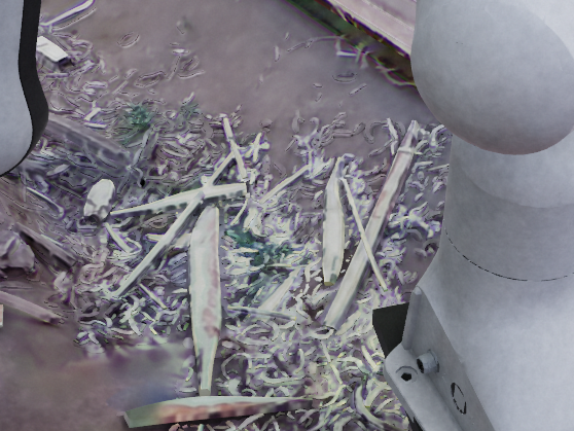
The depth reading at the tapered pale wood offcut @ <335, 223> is 113.1 cm.
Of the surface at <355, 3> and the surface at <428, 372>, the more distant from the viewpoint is the surface at <355, 3>.
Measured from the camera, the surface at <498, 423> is 73.0 cm away.
